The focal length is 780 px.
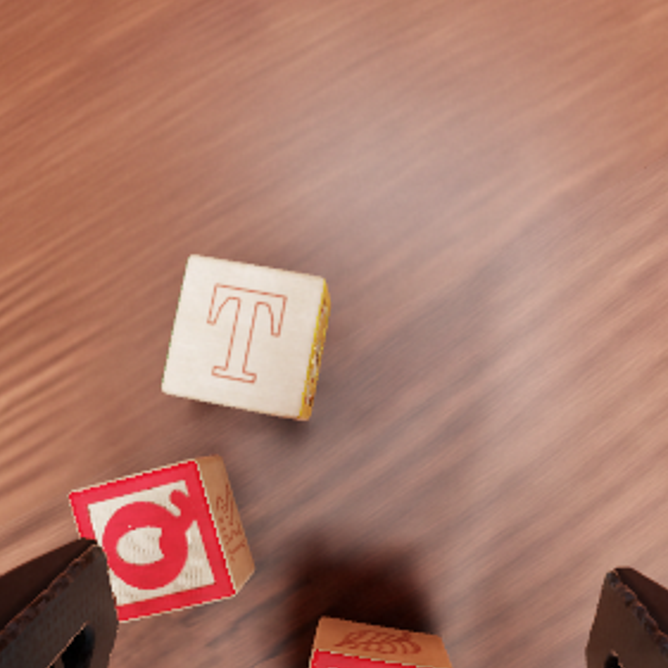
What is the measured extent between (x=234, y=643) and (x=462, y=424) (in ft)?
0.255

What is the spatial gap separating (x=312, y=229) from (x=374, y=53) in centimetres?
5.2

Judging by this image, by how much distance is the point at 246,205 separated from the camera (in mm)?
195

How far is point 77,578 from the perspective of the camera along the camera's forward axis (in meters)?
0.084

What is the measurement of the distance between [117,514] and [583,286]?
12.3 cm

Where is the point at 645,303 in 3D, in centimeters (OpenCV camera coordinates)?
(7.9, -0.7, 18.8)

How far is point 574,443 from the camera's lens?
0.185 metres

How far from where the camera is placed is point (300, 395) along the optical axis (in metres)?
0.157

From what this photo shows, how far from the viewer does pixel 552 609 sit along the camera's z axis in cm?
18.0

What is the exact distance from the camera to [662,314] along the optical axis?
188 mm

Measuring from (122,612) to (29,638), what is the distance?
0.287 feet

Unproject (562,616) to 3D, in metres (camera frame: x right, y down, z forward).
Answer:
(0.056, 0.070, 0.179)

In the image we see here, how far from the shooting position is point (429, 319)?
190mm

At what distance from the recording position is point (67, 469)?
0.618ft

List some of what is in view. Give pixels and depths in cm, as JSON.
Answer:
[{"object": "alphabet block", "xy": [205, 557], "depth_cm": 15.4}]
